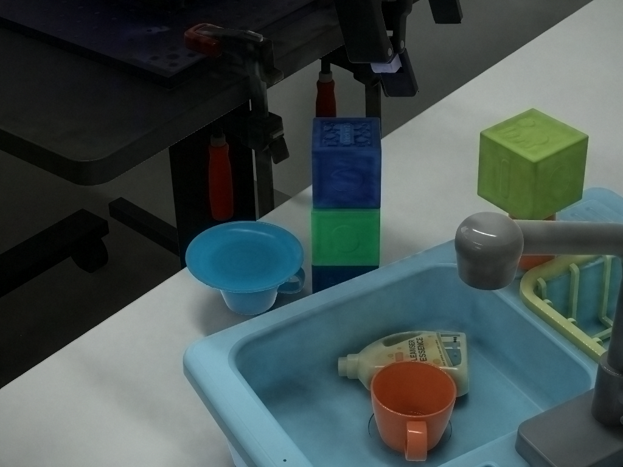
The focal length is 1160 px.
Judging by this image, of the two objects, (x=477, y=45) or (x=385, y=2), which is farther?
(x=477, y=45)

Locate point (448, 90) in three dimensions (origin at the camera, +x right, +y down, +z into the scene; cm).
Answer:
(22.8, -23.7, 192.7)

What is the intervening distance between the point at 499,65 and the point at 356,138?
500 millimetres

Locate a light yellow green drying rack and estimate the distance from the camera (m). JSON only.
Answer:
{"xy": [569, 324], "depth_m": 0.791}

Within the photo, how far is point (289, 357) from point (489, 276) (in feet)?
0.96

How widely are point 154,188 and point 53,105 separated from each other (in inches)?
51.80

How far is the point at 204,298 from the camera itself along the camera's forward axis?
99.8 centimetres

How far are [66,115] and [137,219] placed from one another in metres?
1.05

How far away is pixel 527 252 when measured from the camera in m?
0.58

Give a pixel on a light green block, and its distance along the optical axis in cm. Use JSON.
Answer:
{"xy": [521, 149], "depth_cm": 78.8}

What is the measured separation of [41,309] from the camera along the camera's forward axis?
6.735 ft

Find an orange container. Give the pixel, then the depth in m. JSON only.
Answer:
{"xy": [407, 401], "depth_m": 0.818}

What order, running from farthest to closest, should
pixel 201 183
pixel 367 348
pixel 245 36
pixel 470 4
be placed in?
1. pixel 470 4
2. pixel 201 183
3. pixel 245 36
4. pixel 367 348

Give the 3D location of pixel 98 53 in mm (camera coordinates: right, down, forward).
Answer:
(-205, -173, 1119)

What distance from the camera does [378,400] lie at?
77.1 centimetres

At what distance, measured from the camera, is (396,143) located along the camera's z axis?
120.4cm

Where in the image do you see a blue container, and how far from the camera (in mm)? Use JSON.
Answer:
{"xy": [253, 253], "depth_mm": 974}

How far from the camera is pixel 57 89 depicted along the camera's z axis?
3.555 ft

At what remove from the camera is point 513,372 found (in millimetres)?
841

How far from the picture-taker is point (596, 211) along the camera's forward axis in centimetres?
91.2
